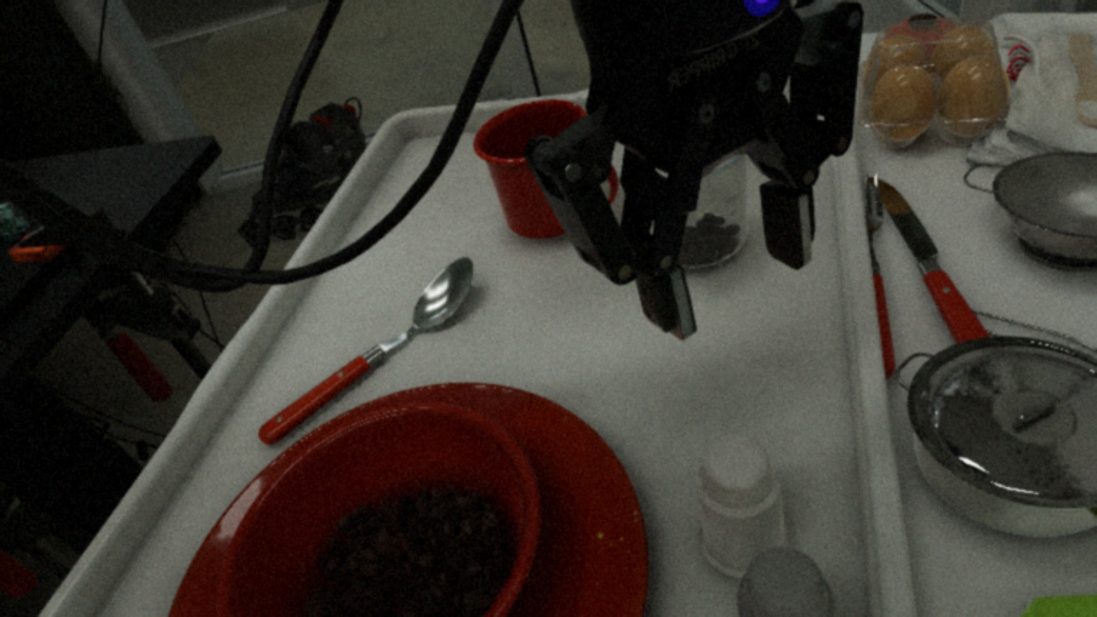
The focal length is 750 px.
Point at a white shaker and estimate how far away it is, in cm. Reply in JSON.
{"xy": [739, 470], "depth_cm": 32.8}
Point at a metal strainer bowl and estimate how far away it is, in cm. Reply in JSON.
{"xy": [1040, 210], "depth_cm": 49.8}
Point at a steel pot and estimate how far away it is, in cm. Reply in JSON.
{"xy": [962, 494], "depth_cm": 35.5}
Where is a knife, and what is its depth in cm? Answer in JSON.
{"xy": [936, 280], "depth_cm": 47.1}
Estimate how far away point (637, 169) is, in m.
0.289
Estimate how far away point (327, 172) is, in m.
2.027
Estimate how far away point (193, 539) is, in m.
0.463
